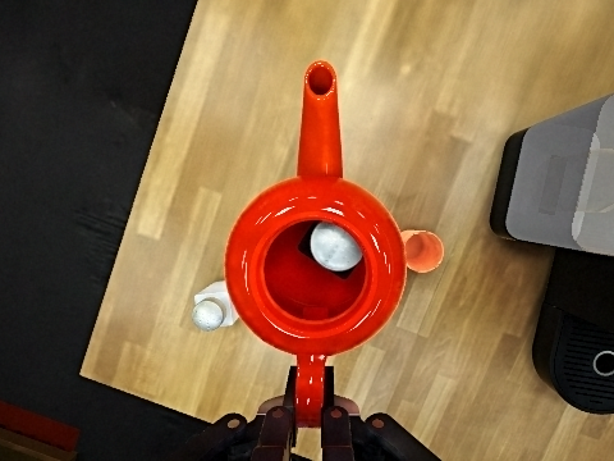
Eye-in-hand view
Input: What's nearer the camera in this picture, the red kettle at x=321, y=325 or the surface at x=440, y=433? Reply in plain English.
Output: Between the red kettle at x=321, y=325 and the surface at x=440, y=433, the one more in the foreground is the red kettle at x=321, y=325.
Input: What's nearer the camera in this picture, the surface at x=316, y=251 or the surface at x=288, y=117? Reply in plain English.
Output: Between the surface at x=316, y=251 and the surface at x=288, y=117, the one more in the foreground is the surface at x=316, y=251.
Input: What's nearer the camera in this picture, the surface at x=505, y=331 or the surface at x=5, y=136? Reply in plain English.
Output: Between the surface at x=505, y=331 and the surface at x=5, y=136, the one more in the foreground is the surface at x=505, y=331.
Input: Checking: how far is the surface at x=544, y=374 from my camera right now? Reply in plain English.
Output: The distance between the camera and the surface at x=544, y=374 comes out to 29.9 centimeters.
Input: does the camera sit more than 75 centimeters from the surface at x=432, y=156
Output: No.
